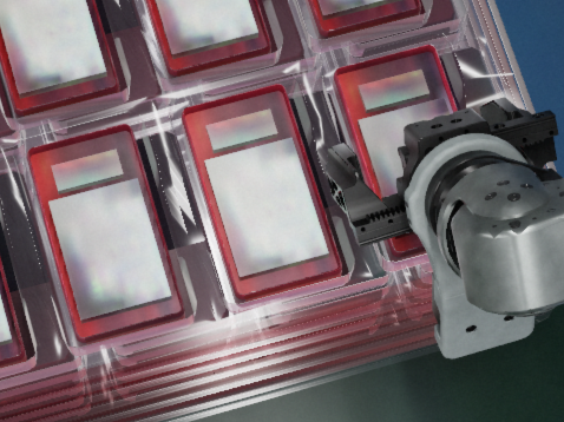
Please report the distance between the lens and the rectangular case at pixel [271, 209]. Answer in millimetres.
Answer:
1196 mm
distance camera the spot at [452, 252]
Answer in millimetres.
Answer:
1054 mm
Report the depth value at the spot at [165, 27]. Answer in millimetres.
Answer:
1234 mm
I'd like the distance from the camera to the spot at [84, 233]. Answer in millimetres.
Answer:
1190 mm
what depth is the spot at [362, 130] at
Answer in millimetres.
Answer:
1214 mm
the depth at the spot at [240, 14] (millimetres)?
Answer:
1237 mm
